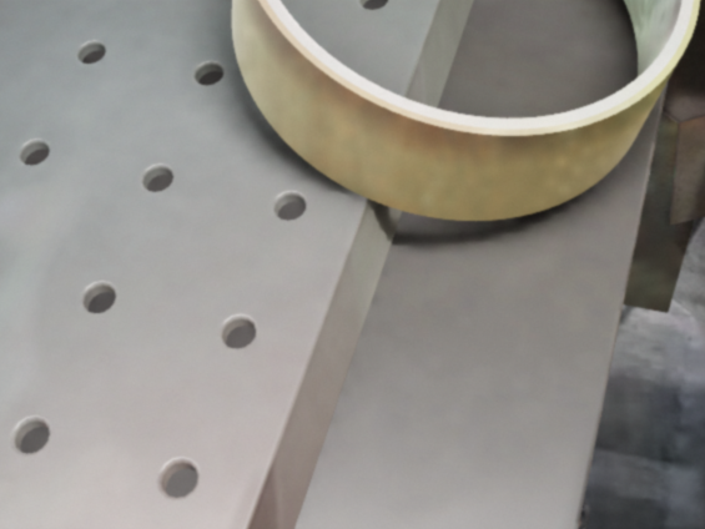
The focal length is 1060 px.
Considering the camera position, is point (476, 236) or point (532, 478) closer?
point (532, 478)

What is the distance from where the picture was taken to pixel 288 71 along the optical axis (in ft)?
0.557

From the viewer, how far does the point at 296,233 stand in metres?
0.180

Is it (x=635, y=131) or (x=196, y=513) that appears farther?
(x=635, y=131)

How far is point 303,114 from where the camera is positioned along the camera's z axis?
0.174 metres

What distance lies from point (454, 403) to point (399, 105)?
50mm

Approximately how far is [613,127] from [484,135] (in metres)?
0.025

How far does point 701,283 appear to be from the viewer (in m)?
1.135

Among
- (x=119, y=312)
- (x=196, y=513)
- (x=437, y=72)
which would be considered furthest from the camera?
(x=437, y=72)

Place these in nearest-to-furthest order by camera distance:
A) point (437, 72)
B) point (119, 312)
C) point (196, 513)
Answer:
point (196, 513), point (119, 312), point (437, 72)

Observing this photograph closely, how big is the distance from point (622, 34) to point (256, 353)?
103 mm

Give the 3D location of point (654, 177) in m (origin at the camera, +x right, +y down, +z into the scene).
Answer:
(0.097, -0.028, 0.342)

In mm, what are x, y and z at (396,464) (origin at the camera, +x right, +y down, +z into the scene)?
(7, 32, 170)

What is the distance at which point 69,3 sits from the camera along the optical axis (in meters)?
0.218

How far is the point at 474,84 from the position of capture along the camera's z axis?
0.693 ft

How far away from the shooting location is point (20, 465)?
6.40 inches

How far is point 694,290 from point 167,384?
1.042 meters

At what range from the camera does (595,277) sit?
0.184 meters

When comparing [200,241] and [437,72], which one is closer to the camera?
[200,241]

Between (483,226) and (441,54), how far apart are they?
39 mm

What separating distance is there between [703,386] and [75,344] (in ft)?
3.247

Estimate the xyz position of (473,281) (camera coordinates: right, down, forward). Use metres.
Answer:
(0.021, 0.003, 0.187)

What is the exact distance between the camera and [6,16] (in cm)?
21.7
